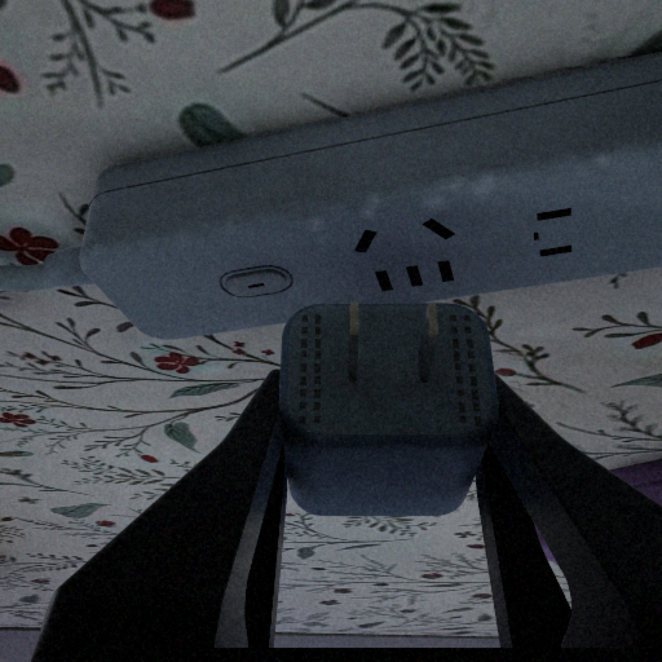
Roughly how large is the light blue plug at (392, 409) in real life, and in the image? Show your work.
Actual size: about 3.8 cm
Edges: (279, 409), (498, 409)
Size in pixels = 498 - 279 = 219 px
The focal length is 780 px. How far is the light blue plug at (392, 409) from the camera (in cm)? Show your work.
Depth = focal length * actual size / size in pixels = 780 * 3.8 / 219 = 13.5 cm
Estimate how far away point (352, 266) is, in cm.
18.1
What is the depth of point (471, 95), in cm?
16.9
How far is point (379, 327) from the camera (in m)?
0.143
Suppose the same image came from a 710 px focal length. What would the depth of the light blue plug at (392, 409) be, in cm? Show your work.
Depth = focal length * actual size / size in pixels = 710 * 3.8 / 219 = 12.3 cm
